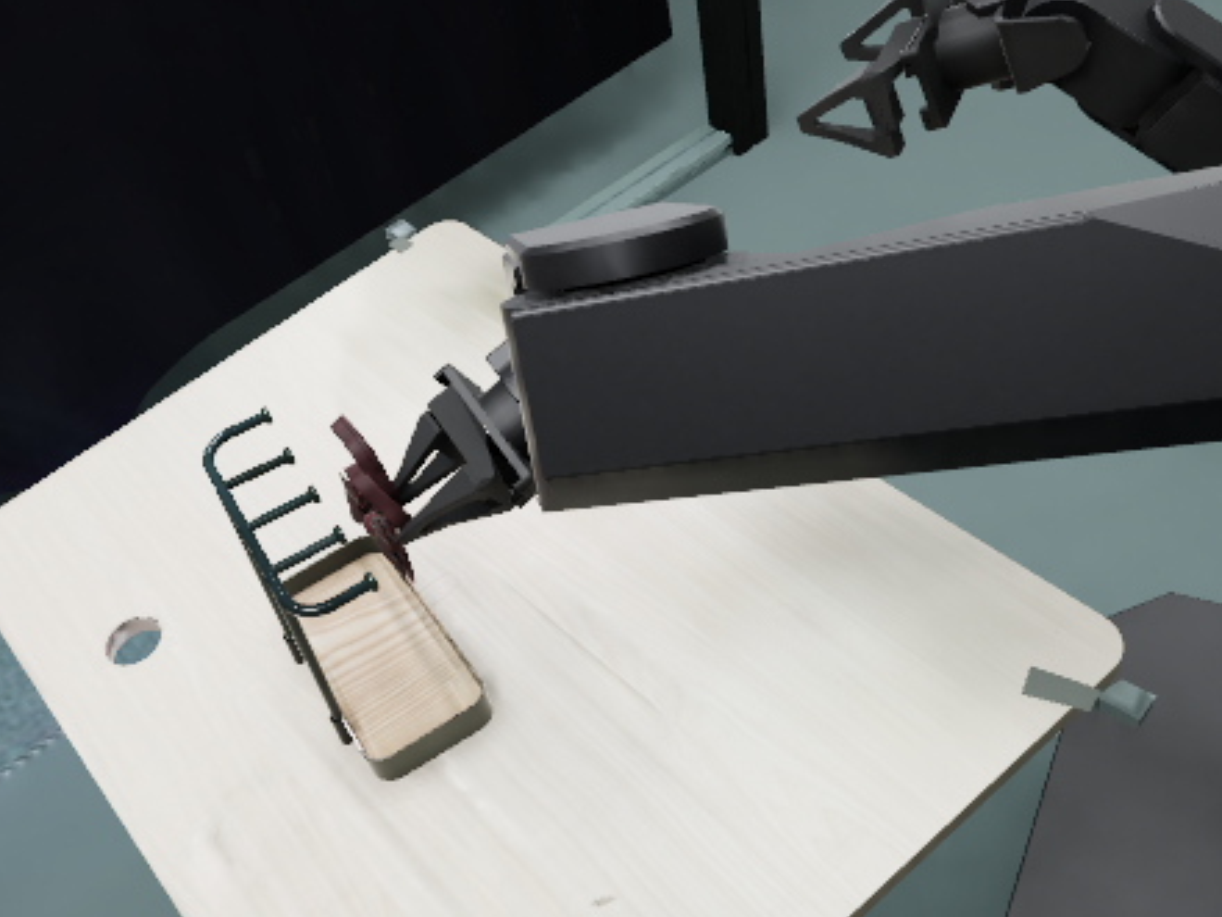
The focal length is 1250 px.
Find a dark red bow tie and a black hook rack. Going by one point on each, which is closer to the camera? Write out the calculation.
Dark red bow tie: pixel (367, 476), depth ≈ 80.6 cm
Black hook rack: pixel (362, 651), depth ≈ 95.7 cm
Compare the depths: 80.6 < 95.7
Closer: dark red bow tie
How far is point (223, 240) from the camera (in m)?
2.029
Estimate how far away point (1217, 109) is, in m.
0.815
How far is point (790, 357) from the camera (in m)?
0.436
